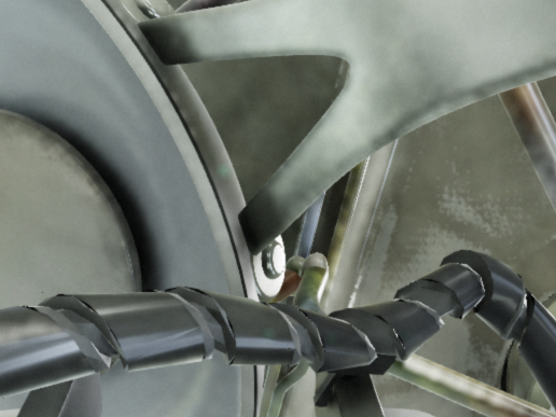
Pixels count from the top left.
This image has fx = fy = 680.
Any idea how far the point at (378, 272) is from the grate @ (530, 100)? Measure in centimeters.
About 9.8 centimeters
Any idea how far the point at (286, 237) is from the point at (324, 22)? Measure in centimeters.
About 15.0 centimeters
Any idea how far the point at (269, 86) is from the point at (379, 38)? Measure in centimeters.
About 13.7 centimeters
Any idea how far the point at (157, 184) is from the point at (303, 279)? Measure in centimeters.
About 5.0 centimeters
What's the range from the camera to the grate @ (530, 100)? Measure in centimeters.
About 13.9 centimeters
